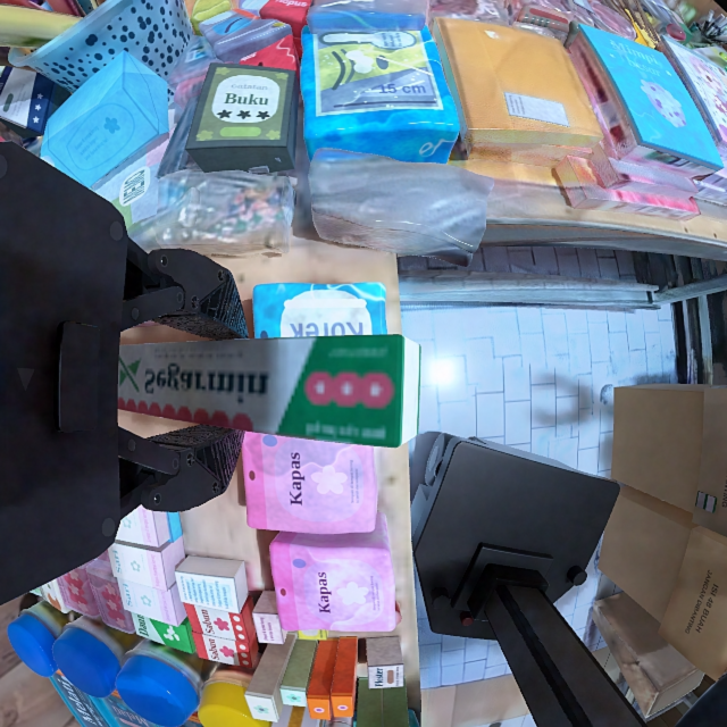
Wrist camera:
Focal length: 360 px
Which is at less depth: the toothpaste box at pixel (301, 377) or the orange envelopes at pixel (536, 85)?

The toothpaste box

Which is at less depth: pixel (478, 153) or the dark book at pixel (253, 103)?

The dark book at pixel (253, 103)

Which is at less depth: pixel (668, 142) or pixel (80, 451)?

Pixel (80, 451)

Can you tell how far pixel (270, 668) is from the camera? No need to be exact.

11 inches

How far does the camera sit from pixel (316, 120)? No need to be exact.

11 inches

